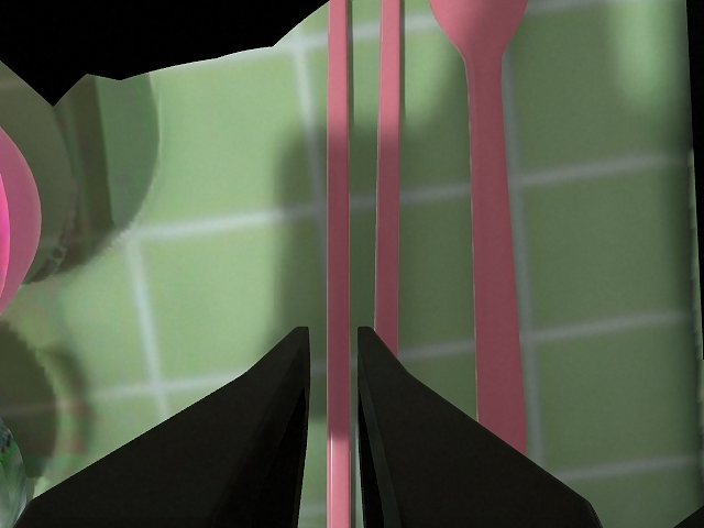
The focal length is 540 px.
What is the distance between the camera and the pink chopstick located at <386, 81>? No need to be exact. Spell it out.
five inches
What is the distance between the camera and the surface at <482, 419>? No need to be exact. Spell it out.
six inches
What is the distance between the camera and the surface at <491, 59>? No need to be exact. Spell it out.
five inches
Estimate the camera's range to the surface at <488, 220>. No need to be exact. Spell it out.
five inches
